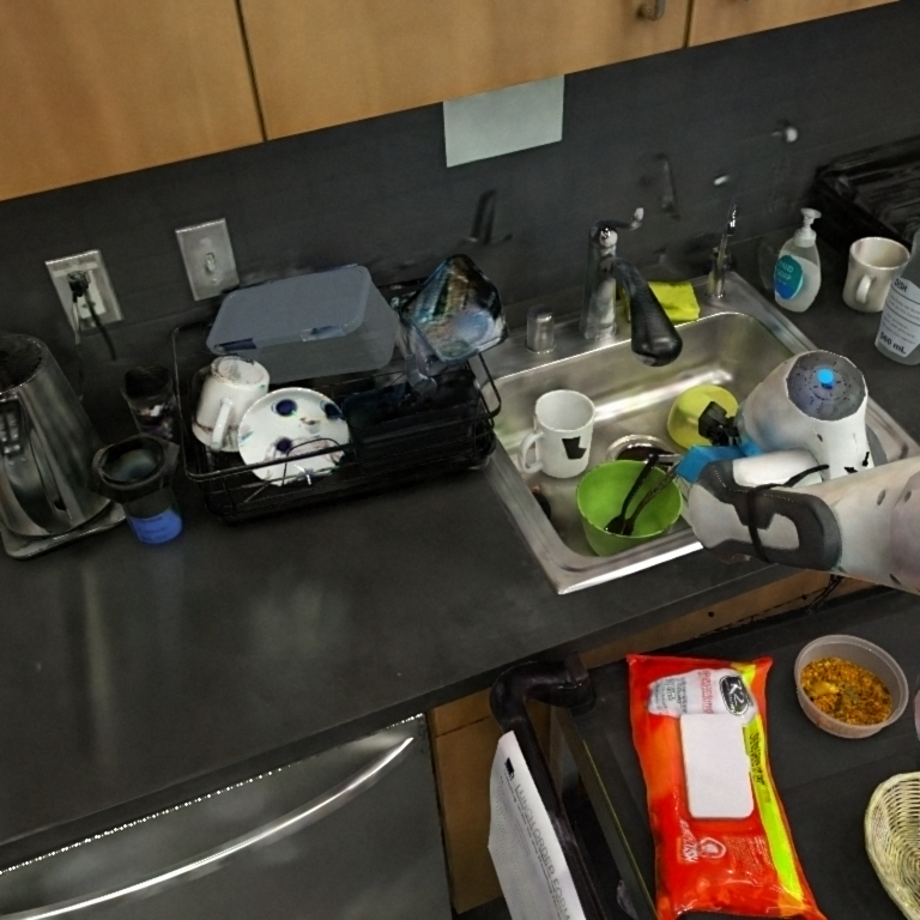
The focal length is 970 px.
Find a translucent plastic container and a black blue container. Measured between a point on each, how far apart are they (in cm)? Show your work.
Translucent plastic container: pixel (338, 318), depth: about 120.8 cm
Black blue container: pixel (134, 470), depth: about 123.0 cm
Gap across the image: about 32.1 cm
Depth gap = 123.0 - 120.8 = 2.2 cm
Distance = sqrt(gap across the image^2 + depth gap^2) = sqrt(32.1^2 + 2.2^2) = 32.2 cm
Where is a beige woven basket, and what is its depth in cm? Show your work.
Location: (884, 864)
Opposite edges: (891, 777), (891, 899)
Size in pixels = 899 - 777 = 122 px
Physical size: about 11.7 cm
Distance from the camera = focal length * physical size / size in pixels = 970 * 11.7 / 122 = 93.0 cm
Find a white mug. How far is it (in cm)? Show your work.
Location: (572, 447)
Opposite edges: (550, 475), (563, 389)
Size in pixels = sqrt((563 - 550)^2 + (475 - 389)^2) = 87 px
Physical size: about 13.0 cm
Distance from the camera = focal length * physical size / size in pixels = 970 * 13.0 / 87 = 144.9 cm
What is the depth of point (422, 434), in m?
1.213
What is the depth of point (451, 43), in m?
0.931
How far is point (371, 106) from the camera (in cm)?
94.2
